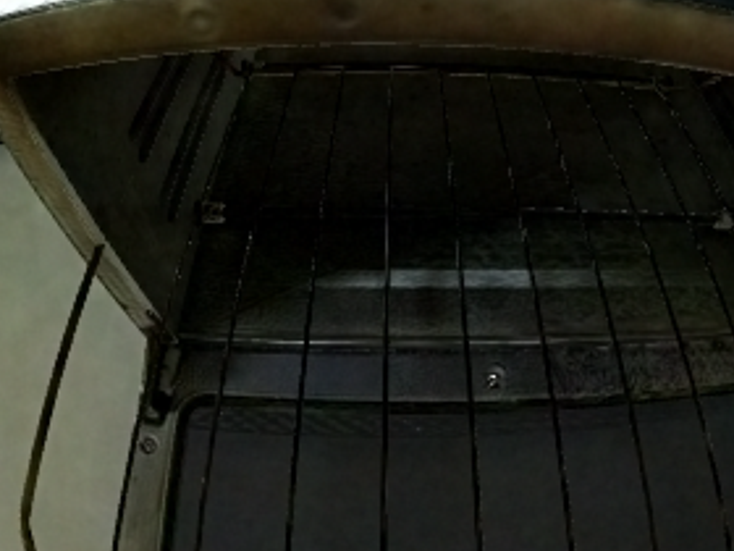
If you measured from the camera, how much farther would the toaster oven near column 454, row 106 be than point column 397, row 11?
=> 24.6 centimeters
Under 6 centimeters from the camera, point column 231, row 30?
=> No
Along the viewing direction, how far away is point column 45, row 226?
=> 39.8 centimeters
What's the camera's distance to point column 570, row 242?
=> 28.7 centimeters
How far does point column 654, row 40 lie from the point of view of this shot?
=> 10.4 centimeters
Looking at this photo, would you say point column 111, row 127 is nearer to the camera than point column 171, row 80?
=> Yes
